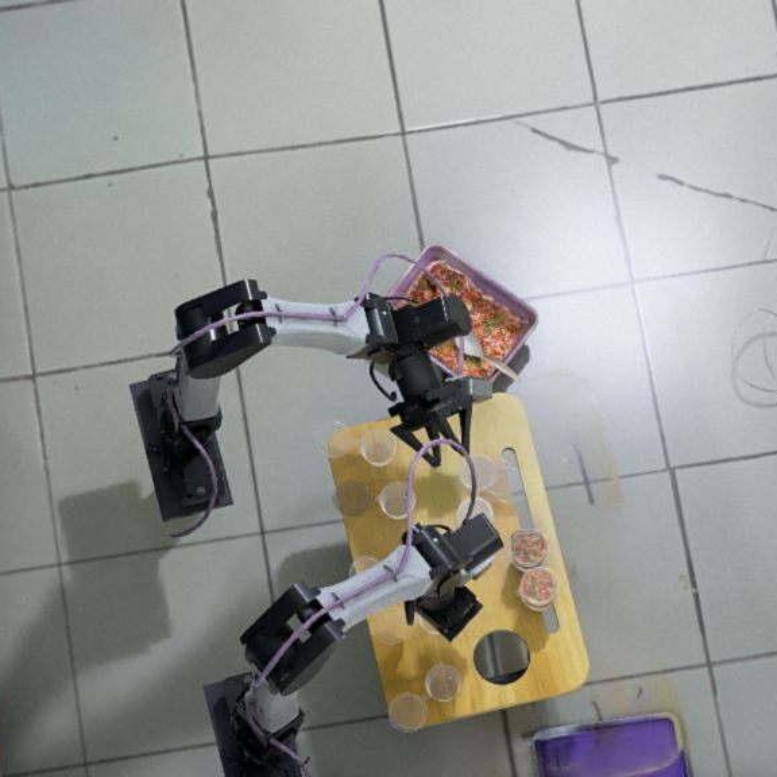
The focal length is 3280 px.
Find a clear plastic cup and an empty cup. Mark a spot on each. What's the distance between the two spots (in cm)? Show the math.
Clear plastic cup: at (443, 683), depth ≈ 456.1 cm
Empty cup: at (348, 505), depth ≈ 461.2 cm
Difference in the image plane ≈ 28.0 cm
Depth difference = 461.2 - 456.1 = 5.1 cm
Total distance = sqrt(difference in the image plane^2 + depth difference^2) = sqrt(28.0^2 + 5.1^2) = 28.5 cm
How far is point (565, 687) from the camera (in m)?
4.561
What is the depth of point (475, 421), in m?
4.684
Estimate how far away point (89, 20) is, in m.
5.100
